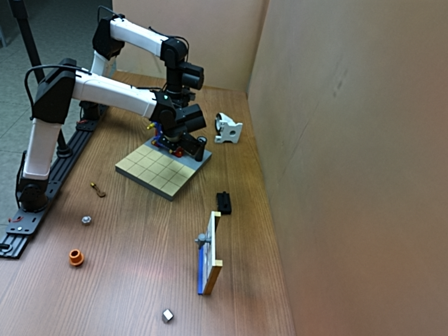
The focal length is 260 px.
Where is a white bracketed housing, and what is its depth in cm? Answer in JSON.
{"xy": [225, 122], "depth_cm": 118.2}
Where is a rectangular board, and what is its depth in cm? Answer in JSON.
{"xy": [160, 172], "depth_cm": 98.8}
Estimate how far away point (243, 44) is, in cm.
150.9
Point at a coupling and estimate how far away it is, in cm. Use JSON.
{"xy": [76, 259], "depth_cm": 69.2}
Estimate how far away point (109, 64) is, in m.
0.95
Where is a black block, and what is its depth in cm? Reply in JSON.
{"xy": [224, 206], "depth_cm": 93.2}
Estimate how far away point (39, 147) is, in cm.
63.7
